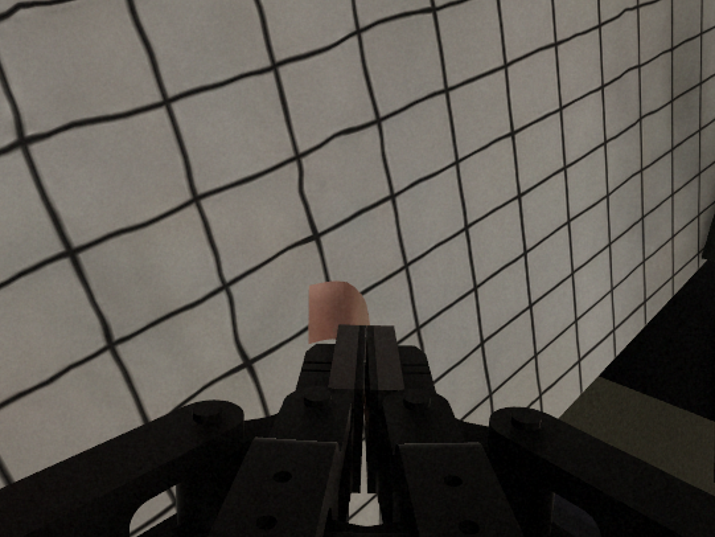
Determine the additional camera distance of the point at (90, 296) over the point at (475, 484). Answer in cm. 13.8
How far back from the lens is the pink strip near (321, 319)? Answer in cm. 19.8
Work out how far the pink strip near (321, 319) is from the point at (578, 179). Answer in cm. 26.7
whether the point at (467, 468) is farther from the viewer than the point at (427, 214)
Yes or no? No.
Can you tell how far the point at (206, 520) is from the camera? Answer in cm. 10.9
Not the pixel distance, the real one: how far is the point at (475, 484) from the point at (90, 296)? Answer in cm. 17.5
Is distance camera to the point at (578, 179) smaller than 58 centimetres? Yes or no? Yes.
